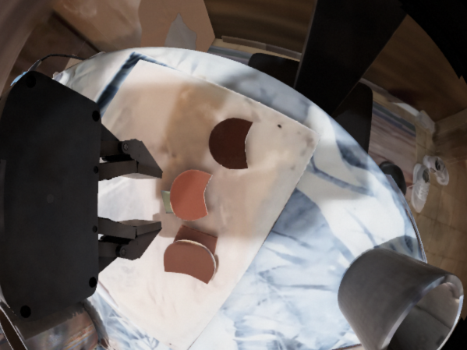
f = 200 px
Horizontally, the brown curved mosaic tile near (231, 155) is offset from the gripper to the right.
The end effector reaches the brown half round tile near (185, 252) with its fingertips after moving 2.9 centimeters right, 4.6 centimeters down and 1.3 centimeters forward.
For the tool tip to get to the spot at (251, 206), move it 8.4 centimeters right, 0.6 centimeters down and 2.2 centimeters forward.
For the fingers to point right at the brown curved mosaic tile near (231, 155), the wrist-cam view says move up.
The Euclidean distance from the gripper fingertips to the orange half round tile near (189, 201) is 3.6 centimeters.
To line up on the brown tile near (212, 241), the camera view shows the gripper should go down.
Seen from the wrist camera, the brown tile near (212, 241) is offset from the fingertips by 5.2 centimeters right.
